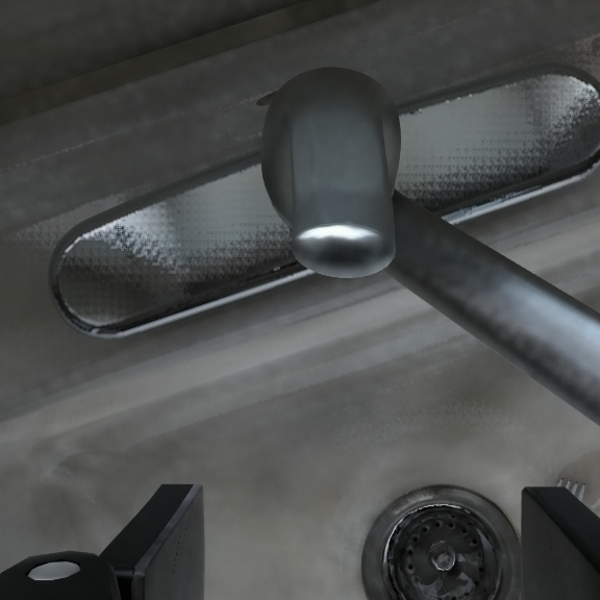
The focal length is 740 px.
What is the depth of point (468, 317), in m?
0.240
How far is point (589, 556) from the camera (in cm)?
8.9
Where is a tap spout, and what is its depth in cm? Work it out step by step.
Pixel: (554, 354)
Edge pixels: (546, 388), (594, 310)
Size in pixels = √((594 − 546)² + (388 − 310)²) = 92 px
Actual size ≈ 2.8 cm
Depth = focal length × actual size / size in pixels = 740 × 2.8 / 92 = 22.5 cm
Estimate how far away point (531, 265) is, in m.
0.439
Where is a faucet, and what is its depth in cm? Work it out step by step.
Pixel: (105, 258)
Edge pixels: (149, 191), (196, 315)
Size in pixels = √((196 − 149)² + (315 − 191)²) = 133 px
Actual size ≈ 5.7 cm
Depth = focal length × actual size / size in pixels = 740 × 5.7 / 133 = 31.7 cm
